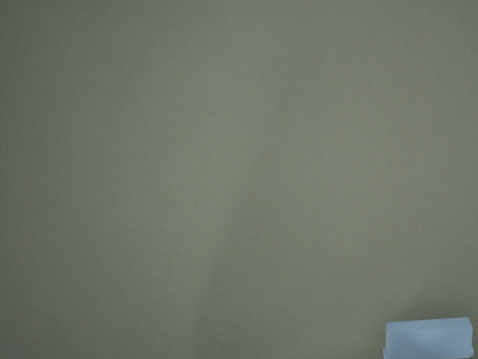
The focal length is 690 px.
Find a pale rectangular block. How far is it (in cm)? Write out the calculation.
Location: (399, 347)
Endpoints: (386, 343), (471, 337)
Size in pixels = sqrt((471 - 386)^2 + (343 - 337)^2) = 85 px
Physical size ≈ 1.4 cm
Distance = focal length * physical size / size in pixels = 690 * 1.4 / 85 = 11.4 cm
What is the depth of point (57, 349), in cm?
11.1
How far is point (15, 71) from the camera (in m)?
0.09
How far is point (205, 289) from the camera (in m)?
0.11
